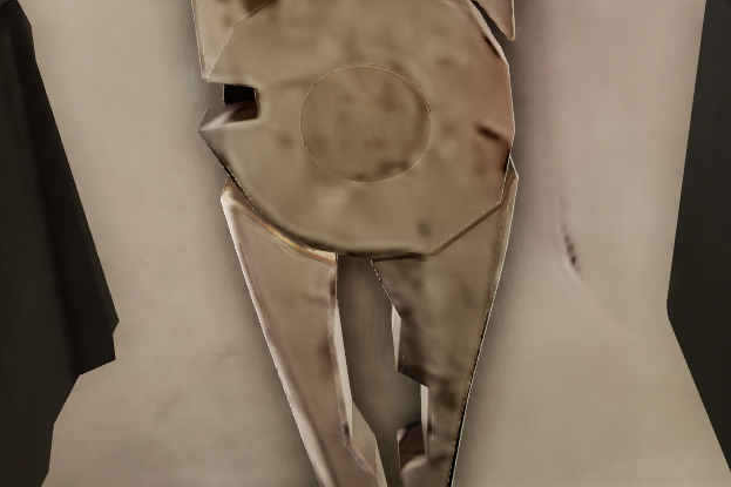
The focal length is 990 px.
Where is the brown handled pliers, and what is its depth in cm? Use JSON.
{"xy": [360, 157], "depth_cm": 8.4}
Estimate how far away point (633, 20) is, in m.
0.094
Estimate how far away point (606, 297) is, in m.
0.104
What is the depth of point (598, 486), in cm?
11.2
